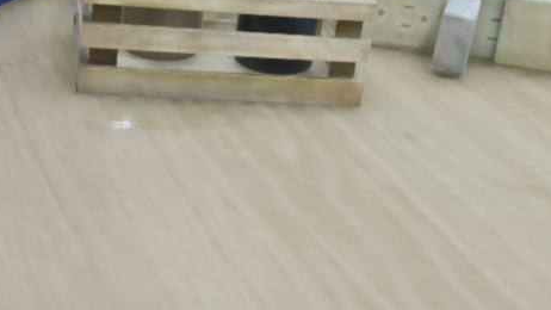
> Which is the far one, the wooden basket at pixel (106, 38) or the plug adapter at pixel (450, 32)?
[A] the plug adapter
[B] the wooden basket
[A]
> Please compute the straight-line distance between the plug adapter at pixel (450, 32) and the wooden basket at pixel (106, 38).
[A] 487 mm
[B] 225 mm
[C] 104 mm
[B]
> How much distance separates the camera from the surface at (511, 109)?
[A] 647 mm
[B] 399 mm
[A]
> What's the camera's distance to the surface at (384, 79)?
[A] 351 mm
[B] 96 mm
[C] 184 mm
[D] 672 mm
[D]
